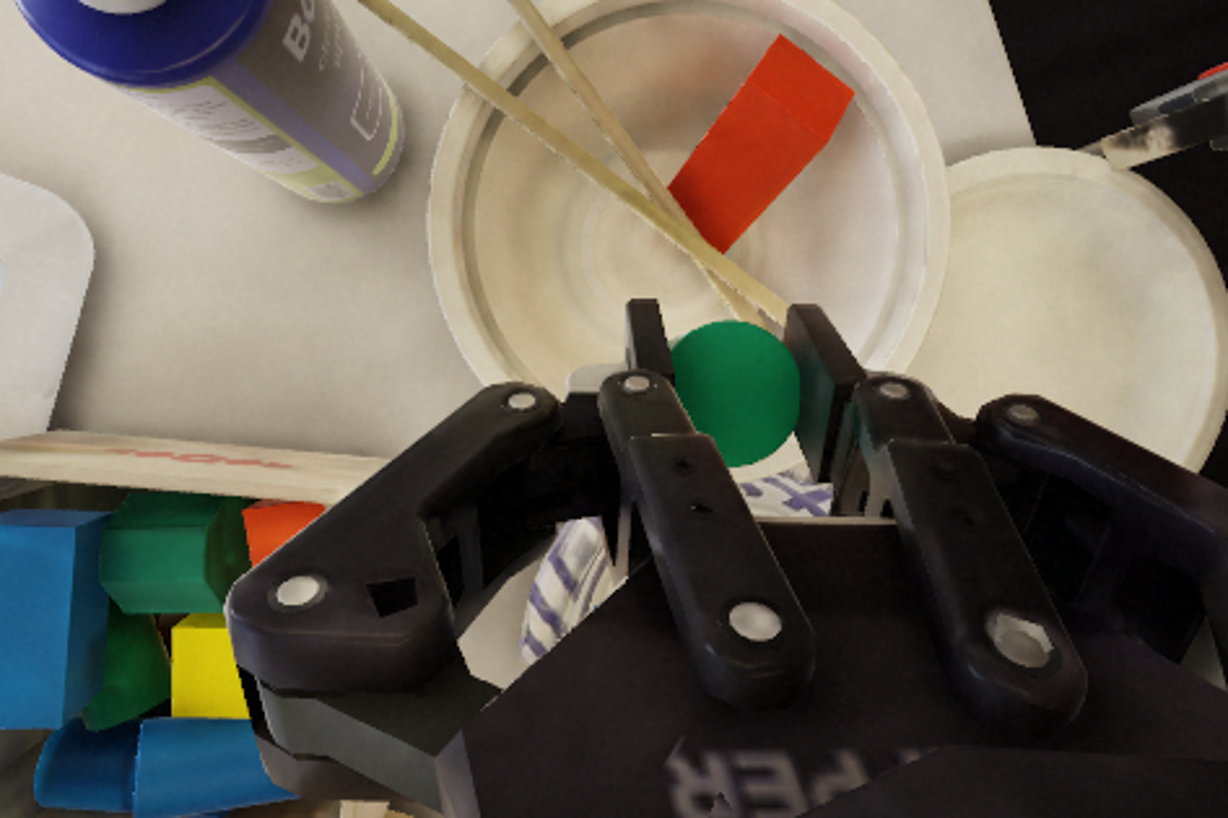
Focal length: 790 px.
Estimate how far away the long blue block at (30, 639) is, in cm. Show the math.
True size: about 6.3 cm
Edge pixels: (24, 729), (40, 509)
Size in the image = sqrt((40 - 24)^2 + (729 - 509)^2) = 221 px
Depth = focal length * true size / size in the image = 790 * 6.3 / 221 = 22.5 cm
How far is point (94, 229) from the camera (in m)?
0.282
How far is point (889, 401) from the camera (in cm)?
12.5
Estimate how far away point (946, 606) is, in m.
0.080
